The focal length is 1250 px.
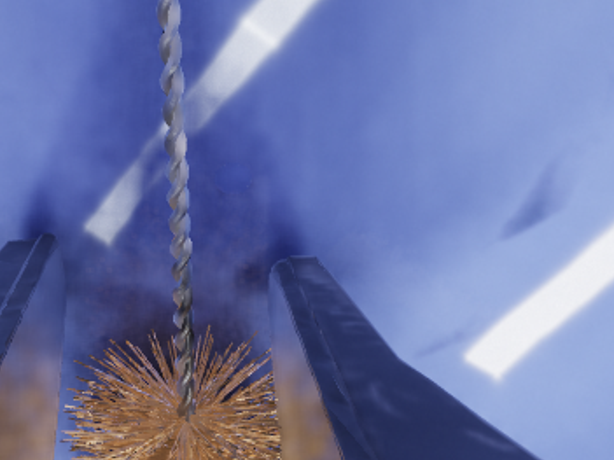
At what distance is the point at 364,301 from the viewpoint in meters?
0.158

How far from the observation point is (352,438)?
94 mm

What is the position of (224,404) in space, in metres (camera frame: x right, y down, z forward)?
(-0.010, 0.021, 0.151)

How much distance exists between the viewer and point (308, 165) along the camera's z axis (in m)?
0.147

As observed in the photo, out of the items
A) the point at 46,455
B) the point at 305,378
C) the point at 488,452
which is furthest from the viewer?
the point at 46,455

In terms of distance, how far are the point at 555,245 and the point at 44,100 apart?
0.064m

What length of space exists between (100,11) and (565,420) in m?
0.085

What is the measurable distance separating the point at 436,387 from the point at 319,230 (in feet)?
0.165

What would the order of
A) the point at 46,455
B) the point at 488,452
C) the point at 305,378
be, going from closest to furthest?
the point at 488,452 < the point at 305,378 < the point at 46,455

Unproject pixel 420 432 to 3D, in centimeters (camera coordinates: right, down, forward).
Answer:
(0.9, 1.5, 9.5)

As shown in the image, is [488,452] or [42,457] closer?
[488,452]

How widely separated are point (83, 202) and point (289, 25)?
3.3 cm

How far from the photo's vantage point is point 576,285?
159mm

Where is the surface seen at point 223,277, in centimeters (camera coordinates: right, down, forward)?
(-1.0, 0.6, 15.5)

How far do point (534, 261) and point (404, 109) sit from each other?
0.091ft

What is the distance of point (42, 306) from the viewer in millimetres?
131

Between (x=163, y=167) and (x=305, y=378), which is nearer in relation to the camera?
(x=305, y=378)

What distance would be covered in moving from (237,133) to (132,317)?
30 mm

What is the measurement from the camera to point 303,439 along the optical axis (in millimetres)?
118

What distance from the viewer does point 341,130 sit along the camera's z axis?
5.68 inches

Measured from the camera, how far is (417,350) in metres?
0.163

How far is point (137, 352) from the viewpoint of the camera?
0.506 ft

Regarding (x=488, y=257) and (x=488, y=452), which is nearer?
(x=488, y=452)
